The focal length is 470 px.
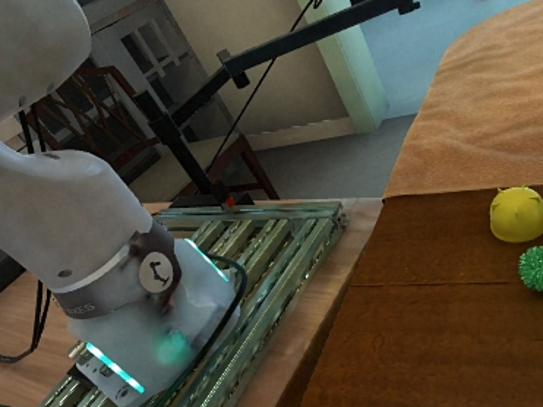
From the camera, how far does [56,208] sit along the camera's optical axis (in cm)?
43.0

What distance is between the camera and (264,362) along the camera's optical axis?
541 millimetres

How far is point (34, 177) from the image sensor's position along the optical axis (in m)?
0.42

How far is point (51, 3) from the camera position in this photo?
1.429ft

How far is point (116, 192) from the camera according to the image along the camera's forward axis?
469 millimetres

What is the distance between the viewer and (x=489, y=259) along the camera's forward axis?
426mm

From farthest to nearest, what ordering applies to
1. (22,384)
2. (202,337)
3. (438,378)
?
(22,384), (202,337), (438,378)

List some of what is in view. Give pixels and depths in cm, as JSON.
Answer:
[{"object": "yellow spiked dome", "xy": [532, 220], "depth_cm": 40.9}]

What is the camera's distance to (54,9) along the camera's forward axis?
43.6 cm

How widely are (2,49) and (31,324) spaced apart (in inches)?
25.01

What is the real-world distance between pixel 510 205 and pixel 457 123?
9.84 inches

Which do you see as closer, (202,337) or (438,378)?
(438,378)

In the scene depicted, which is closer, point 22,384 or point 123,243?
point 123,243

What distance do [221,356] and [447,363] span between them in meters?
0.26

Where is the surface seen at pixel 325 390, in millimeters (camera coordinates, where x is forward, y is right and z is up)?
(410, 50, -164)

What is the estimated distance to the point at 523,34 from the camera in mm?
786

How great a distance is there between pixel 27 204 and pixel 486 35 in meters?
0.81

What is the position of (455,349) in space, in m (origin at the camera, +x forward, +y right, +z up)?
(0.371, 0.155, -0.123)
